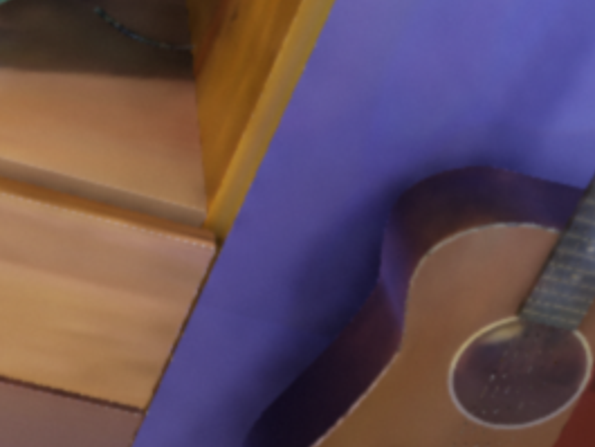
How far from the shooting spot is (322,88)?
1.065 metres

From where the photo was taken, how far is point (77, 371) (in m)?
0.661

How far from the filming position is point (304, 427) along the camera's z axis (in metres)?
1.136

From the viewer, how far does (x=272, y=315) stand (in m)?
1.221

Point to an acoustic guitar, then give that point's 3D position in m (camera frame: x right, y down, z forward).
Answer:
(481, 335), at (0.157, 0.096, 1.067)

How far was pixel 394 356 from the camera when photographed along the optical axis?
41.99 inches

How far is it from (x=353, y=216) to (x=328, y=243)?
1.53 inches

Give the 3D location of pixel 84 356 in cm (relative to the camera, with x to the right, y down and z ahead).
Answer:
(-11.9, 7.4, 65.5)

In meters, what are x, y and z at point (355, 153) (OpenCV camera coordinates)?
(0.054, -0.066, 1.113)

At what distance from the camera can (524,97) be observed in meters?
1.098

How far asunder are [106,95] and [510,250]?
0.456 metres

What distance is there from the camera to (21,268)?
613 mm

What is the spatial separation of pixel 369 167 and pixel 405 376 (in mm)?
194

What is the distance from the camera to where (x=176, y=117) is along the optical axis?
0.692 m
